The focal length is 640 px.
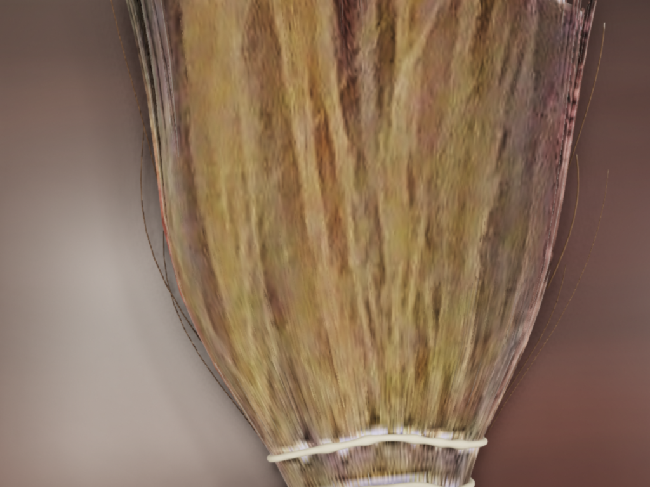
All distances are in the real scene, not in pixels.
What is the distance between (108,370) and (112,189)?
5.7 cm

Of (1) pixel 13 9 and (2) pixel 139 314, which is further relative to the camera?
(1) pixel 13 9

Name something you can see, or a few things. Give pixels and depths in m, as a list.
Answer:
- broom (402, 321): 0.178 m

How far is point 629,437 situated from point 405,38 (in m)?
0.14

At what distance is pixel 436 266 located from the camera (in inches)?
7.20

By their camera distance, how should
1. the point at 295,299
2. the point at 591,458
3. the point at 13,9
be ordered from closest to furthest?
the point at 295,299
the point at 591,458
the point at 13,9

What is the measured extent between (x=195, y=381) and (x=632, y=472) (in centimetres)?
13.7

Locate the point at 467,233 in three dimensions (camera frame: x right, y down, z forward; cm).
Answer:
(4.2, -0.3, 18.9)

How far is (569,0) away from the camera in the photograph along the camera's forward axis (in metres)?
0.25

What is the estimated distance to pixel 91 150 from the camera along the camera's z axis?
0.687 ft

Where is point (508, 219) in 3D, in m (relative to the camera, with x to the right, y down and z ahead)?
(0.055, -0.007, 0.192)

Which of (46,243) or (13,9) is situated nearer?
(46,243)

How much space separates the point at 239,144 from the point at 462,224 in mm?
69

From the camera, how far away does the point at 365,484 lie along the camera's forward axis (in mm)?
165

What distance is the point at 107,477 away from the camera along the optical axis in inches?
7.19

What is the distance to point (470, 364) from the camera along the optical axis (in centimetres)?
18.0

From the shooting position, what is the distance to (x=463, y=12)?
0.20 metres

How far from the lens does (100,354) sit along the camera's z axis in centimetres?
19.2
